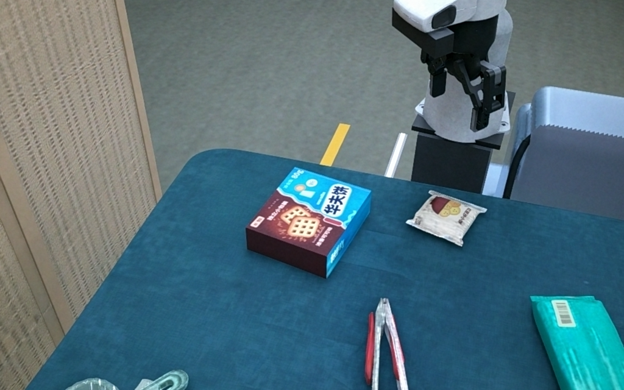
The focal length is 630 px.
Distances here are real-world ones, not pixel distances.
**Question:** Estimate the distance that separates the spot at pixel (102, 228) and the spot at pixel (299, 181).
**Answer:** roughly 0.752 m

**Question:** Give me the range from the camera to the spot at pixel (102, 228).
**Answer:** roughly 1.572 m

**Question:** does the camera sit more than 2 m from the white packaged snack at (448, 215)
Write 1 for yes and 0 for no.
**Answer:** 0

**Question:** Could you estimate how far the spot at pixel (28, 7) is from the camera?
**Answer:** roughly 1.173 m

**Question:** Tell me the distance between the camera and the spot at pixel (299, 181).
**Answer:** roughly 1.023 m

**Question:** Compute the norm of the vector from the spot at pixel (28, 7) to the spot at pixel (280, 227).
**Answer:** roughly 0.666 m

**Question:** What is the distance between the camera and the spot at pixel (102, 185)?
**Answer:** roughly 1.533 m

